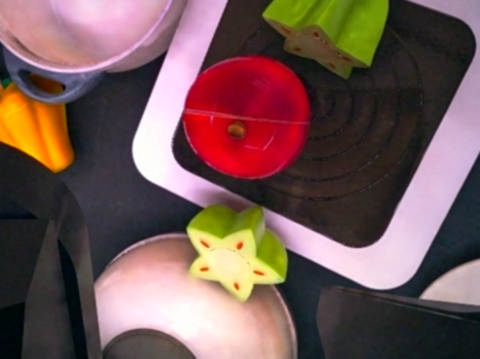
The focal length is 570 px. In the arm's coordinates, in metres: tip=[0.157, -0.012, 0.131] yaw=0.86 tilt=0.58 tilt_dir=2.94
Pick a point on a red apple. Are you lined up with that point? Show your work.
Red apple: pixel (236, 91)
Where the gripper would land: (258, 216)
Gap right in the picture ≈ -0.005 m
Gap up in the picture ≈ 0.055 m
Picture right, in the arm's axes = (cos(yaw), sin(yaw)) = (cos(0.86), sin(0.86)) = (0.652, 0.758)
Picture up, in the arm's axes = (-sin(yaw), cos(yaw)) = (-0.758, 0.652)
Move = gap right * picture right + gap up * picture up = -0.005 * (0.652, 0.758) + 0.055 * (-0.758, 0.652) = (-0.045, 0.032) m
New position = tip + move = (0.157, -0.012) + (-0.045, 0.032) = (0.112, 0.020) m
Distance to move = sqrt((-0.045)^2 + 0.032^2) = 0.055 m
Lined up (within 0.02 m)? 0.055 >= 0.02, so no
